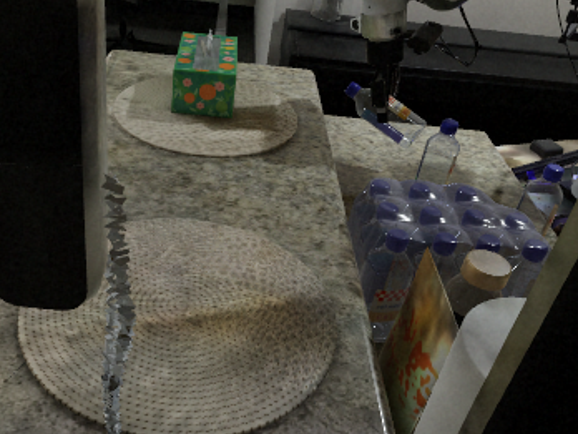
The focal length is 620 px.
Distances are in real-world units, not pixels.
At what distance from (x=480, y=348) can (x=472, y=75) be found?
6.486ft

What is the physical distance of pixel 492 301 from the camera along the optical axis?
24.51 inches

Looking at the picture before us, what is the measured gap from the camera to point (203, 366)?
696 millimetres

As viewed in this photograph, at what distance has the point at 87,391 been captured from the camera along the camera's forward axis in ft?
2.09

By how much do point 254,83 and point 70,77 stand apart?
1152 millimetres

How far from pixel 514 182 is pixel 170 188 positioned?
2.728 feet

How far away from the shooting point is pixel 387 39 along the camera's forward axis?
125.1cm

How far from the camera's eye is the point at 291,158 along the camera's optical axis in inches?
45.06

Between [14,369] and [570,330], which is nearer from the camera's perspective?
[570,330]

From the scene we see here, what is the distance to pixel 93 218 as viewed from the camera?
33.7 centimetres

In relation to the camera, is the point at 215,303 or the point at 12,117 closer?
the point at 12,117

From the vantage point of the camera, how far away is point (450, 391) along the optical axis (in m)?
0.58

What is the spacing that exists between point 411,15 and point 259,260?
81.31 inches

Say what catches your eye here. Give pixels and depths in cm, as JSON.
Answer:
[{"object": "round placemat", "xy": [151, 115], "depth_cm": 119.0}, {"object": "clear rounded container", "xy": [331, 7], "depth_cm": 247.2}, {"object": "green tissue box", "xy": [198, 75], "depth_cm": 117.3}]

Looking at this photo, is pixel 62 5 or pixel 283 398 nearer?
pixel 62 5

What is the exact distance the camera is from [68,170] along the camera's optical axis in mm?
311

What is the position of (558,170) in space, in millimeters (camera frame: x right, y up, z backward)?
(454, 79, -1120)

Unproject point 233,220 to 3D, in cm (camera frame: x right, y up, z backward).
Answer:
(-8.8, -0.5, -95.3)
